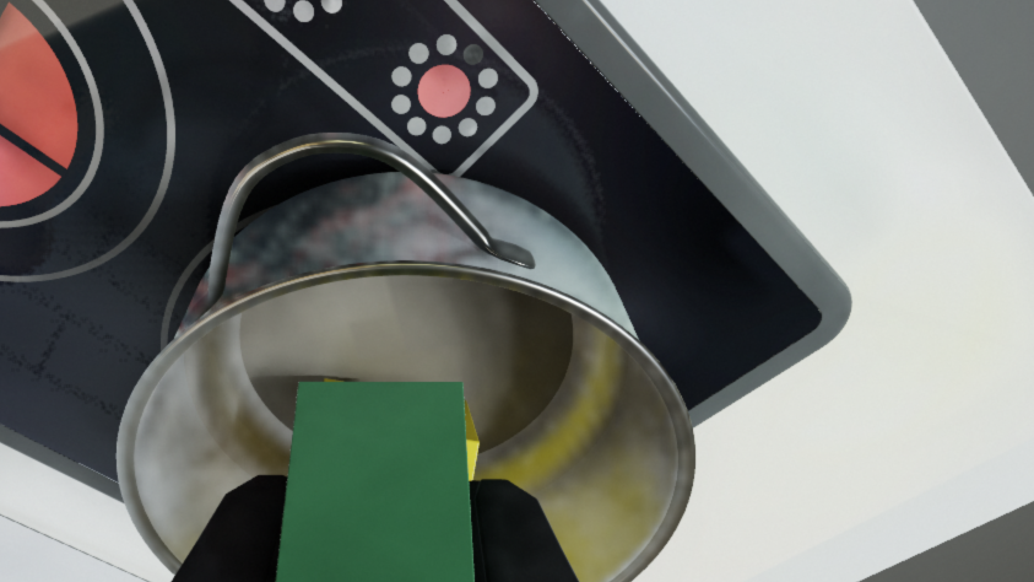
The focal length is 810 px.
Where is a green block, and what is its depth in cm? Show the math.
Pixel: (399, 528)
Opposite edges: (280, 534), (471, 534)
Span in pixels = 471 - 280 = 191 px
Physical span ~ 2.6 cm
Depth = focal length * physical span / span in pixels = 810 * 2.6 / 191 = 11.0 cm
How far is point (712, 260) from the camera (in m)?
0.194
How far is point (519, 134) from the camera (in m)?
0.173
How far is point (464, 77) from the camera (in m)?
0.165
